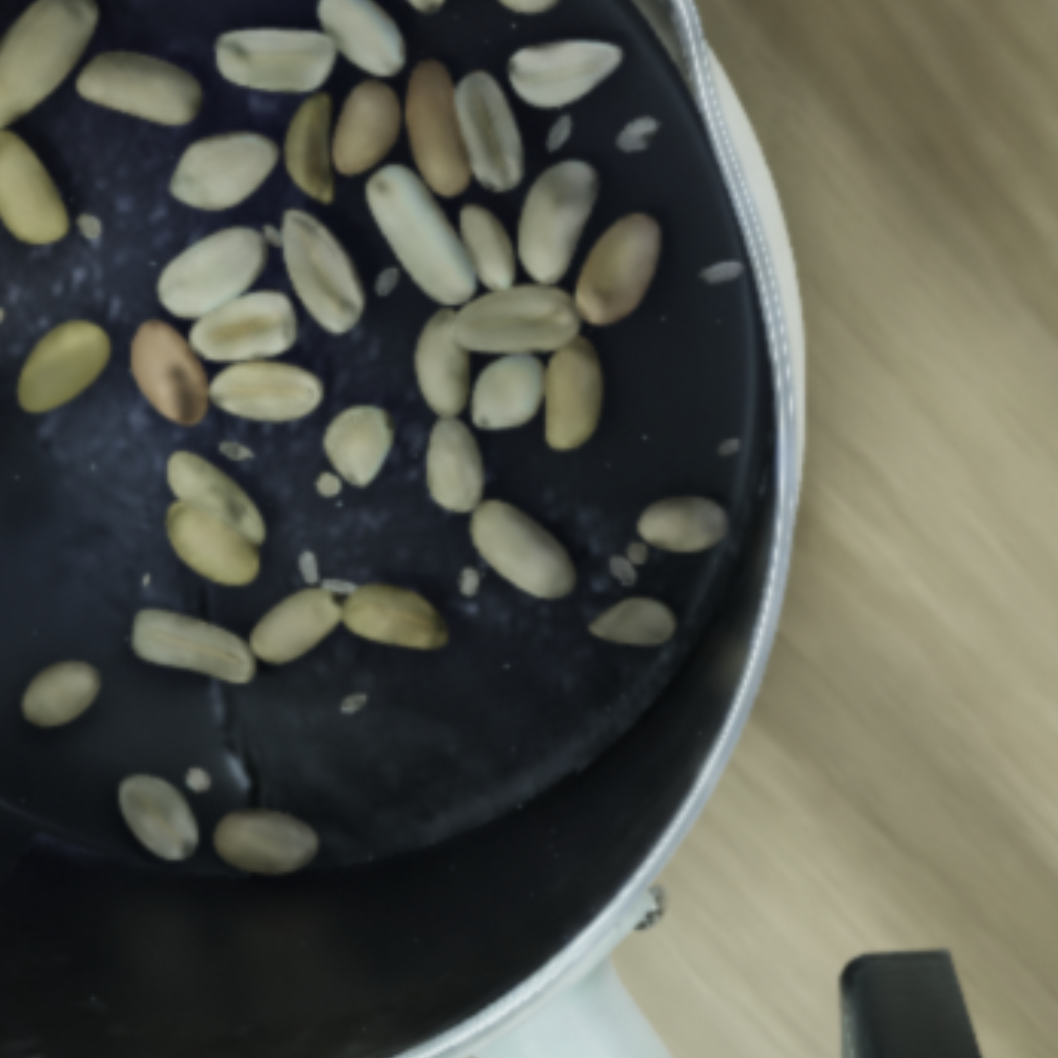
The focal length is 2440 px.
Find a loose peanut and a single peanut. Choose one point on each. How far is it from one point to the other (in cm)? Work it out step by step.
Loose peanut: pixel (172, 638), depth ≈ 35.0 cm
Single peanut: pixel (187, 397), depth ≈ 34.0 cm
Difference across the image ≈ 3.4 cm
Depth difference = 35.0 - 34.0 = 1.0 cm
Total distance = sqrt(difference across the image^2 + depth difference^2) = sqrt(3.4^2 + 1.0^2) = 3.5 cm
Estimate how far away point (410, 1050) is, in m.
0.29
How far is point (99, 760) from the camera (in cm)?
35.9
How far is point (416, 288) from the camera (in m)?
0.34
